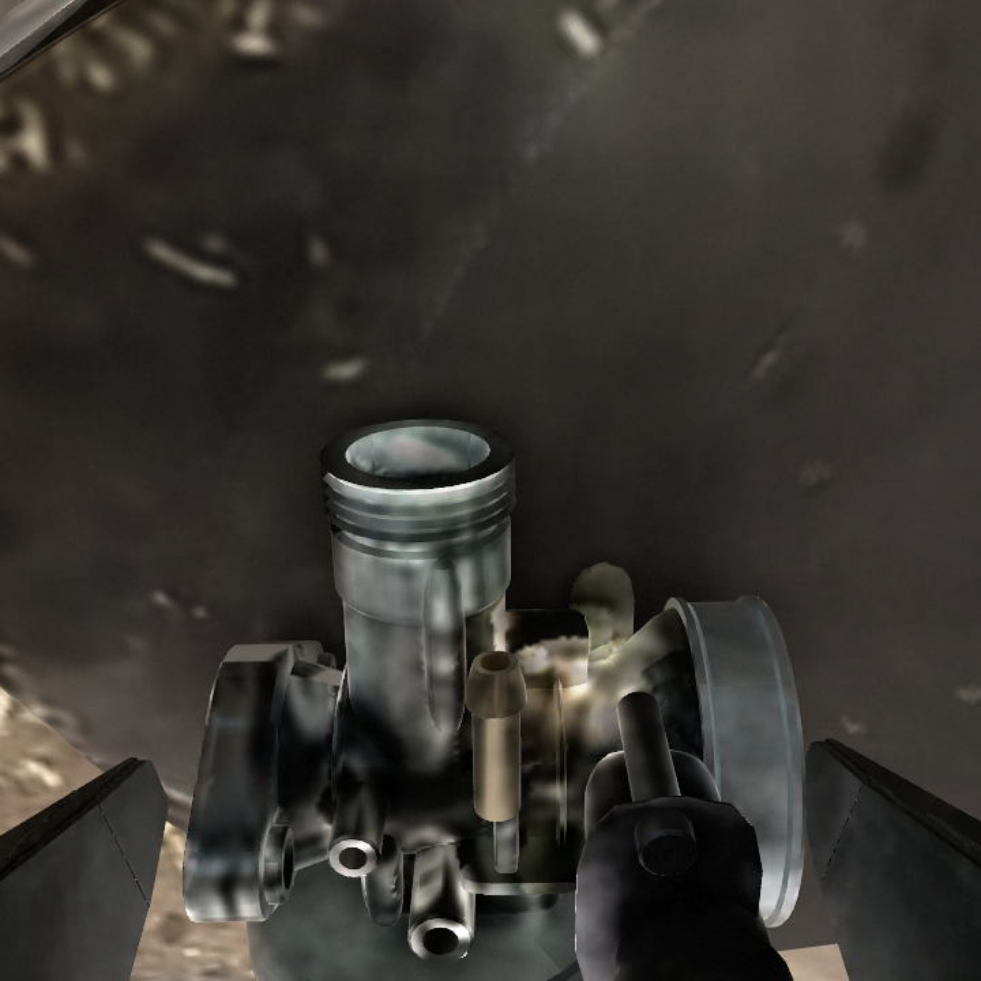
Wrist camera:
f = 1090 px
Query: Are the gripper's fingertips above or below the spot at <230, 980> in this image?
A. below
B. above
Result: B
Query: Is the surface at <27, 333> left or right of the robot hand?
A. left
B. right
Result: A
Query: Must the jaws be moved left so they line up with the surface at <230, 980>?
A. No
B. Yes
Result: B
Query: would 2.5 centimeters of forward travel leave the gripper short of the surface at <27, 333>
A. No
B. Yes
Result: B
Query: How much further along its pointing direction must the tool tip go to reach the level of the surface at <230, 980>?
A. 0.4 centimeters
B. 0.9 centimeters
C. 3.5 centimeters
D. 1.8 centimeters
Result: C
